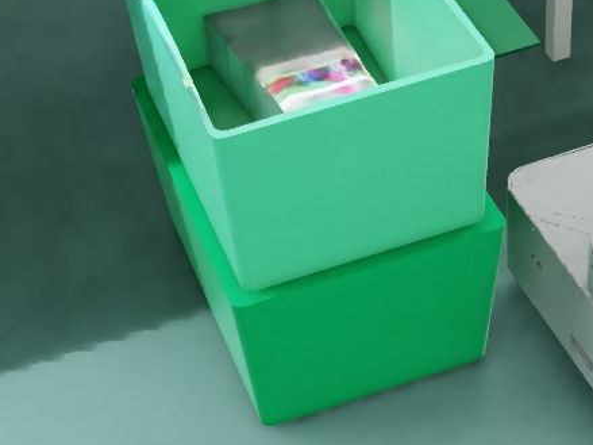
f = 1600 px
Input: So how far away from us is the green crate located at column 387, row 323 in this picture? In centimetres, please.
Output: 261 cm.
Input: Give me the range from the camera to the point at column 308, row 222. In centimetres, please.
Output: 242 cm.
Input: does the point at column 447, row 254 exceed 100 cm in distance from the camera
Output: Yes.
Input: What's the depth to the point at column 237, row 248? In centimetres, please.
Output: 241 cm.
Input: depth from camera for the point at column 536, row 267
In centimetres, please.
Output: 269 cm.
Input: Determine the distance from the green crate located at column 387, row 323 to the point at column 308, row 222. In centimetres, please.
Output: 29 cm.
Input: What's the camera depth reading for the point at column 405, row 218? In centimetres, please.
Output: 249 cm.
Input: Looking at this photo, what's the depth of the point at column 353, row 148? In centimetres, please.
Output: 235 cm.
